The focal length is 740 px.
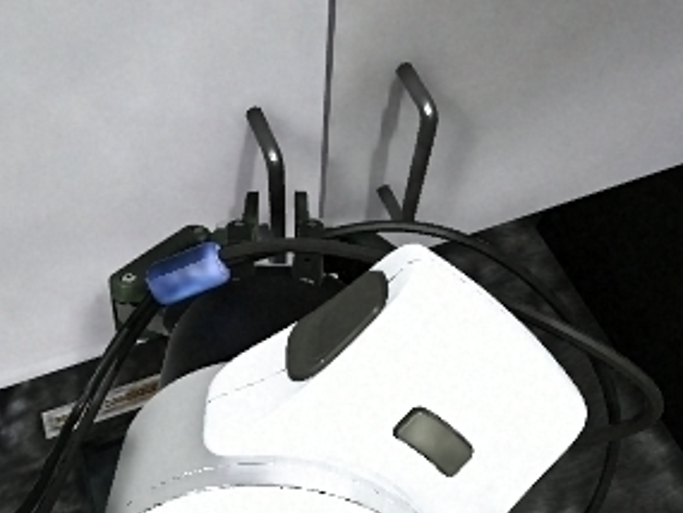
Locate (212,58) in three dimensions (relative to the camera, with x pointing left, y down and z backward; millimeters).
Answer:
(54, -82, -303)

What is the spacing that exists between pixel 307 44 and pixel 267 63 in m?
0.02

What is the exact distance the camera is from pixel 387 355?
168mm

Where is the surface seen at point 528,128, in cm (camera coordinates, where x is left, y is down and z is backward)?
(-10.9, -7.5, -45.1)

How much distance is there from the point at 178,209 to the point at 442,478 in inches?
9.39

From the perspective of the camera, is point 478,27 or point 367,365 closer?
point 367,365

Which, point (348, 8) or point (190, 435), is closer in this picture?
point (190, 435)

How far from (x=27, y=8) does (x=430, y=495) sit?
0.676ft

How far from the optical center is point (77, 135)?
0.31 m

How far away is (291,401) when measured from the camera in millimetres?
167

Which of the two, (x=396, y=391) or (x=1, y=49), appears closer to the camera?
(x=396, y=391)

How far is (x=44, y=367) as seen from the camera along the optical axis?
1.507 ft

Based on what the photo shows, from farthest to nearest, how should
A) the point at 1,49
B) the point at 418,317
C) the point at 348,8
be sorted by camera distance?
the point at 348,8, the point at 1,49, the point at 418,317

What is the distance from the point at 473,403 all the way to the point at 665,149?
43.4 cm

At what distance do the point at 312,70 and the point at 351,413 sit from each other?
0.20 metres

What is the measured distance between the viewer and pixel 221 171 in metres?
0.37

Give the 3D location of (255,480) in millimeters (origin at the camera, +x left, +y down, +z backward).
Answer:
(19, 49, -161)

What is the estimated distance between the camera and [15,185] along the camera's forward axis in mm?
316

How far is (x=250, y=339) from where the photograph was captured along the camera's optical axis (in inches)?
8.57

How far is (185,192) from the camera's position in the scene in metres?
0.37

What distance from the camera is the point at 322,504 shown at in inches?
6.24

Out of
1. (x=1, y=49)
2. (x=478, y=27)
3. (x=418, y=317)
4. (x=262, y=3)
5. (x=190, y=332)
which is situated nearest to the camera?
(x=418, y=317)

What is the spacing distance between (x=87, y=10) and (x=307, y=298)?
13.2 cm
